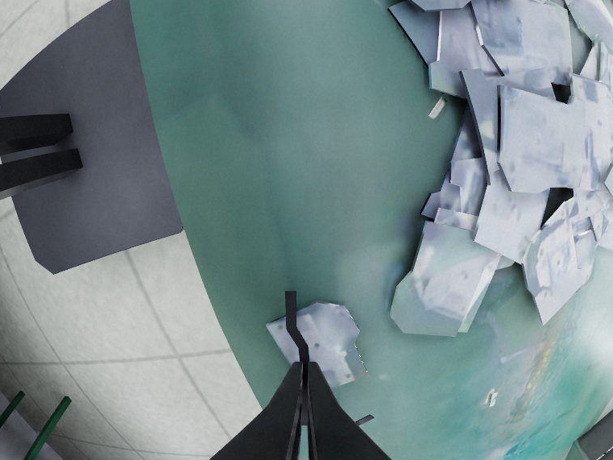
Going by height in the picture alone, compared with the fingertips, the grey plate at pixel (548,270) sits higher.
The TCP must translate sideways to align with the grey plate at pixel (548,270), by 108 millimetres to the right.
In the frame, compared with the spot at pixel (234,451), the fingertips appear higher.
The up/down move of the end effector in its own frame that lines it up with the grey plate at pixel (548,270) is 38 millimetres up.
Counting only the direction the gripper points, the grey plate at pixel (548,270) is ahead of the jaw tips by 13 millimetres.
